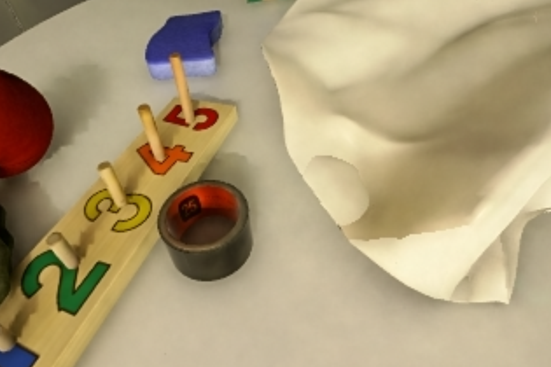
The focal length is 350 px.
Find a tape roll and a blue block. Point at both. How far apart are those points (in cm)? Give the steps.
Tape roll: at (212, 256), depth ≈ 15.9 cm
Blue block: at (202, 27), depth ≈ 36.4 cm
Offset across the image ≈ 18.7 cm
Depth offset = 36.4 − 15.9 = 20.5 cm
Distance = √(offset across the image² + depth offset²) = √(18.7² + 20.5²) = 27.7 cm
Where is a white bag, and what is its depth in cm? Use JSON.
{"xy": [490, 72], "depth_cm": 17.5}
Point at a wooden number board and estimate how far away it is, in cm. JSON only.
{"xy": [93, 235], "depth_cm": 18.7}
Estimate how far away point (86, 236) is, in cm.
18.7
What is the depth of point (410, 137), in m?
0.172
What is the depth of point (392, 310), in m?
0.155
